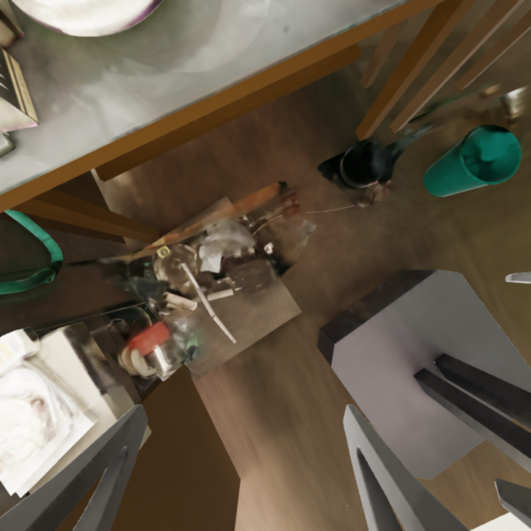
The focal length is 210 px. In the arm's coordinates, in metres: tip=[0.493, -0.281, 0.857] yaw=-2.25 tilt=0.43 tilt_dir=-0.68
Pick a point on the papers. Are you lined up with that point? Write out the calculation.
Papers: pixel (60, 426)
Going straight down, the gripper lands at: (263, 285)
Offset right in the image ~ -0.322 m
Offset up in the image ~ -0.182 m
Image right, in the arm's axes = (cos(yaw), sin(yaw)) = (cos(-2.25), sin(-2.25)) = (-0.628, -0.778)
Image up, in the arm's axes = (-sin(yaw), cos(yaw)) = (0.778, -0.628)
Move = offset right * image right + offset up * image up = -0.322 * (-0.628, -0.778) + (-0.182) * (0.778, -0.628) = (0.061, 0.365) m
Target = tip + move = (0.493, -0.281) + (0.061, 0.365) = (0.554, 0.084) m
Distance to move = sqrt(0.061**2 + 0.365**2) = 0.370 m
Lined up (within 0.02 m)? 0.370 >= 0.02, so no
